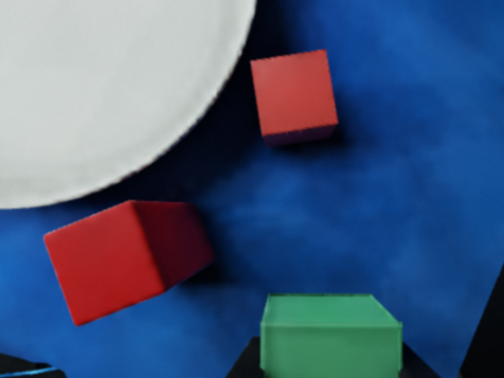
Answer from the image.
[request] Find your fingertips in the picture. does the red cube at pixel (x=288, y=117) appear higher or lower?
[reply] Higher.
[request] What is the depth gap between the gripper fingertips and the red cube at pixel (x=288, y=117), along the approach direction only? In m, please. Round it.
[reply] Roughly 0.06 metres.
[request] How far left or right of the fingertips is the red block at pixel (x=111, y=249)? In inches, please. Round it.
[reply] Left 2 inches.
